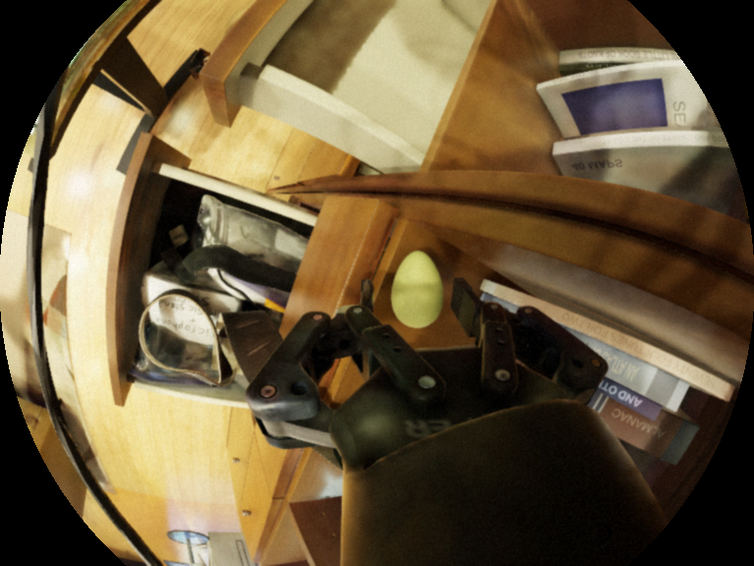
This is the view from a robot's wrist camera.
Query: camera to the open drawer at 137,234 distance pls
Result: Around 21.6 cm
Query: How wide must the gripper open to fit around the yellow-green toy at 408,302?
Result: Around 3.4 cm
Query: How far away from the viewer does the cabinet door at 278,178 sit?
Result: Around 74.1 cm
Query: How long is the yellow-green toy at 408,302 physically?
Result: Around 5.1 cm
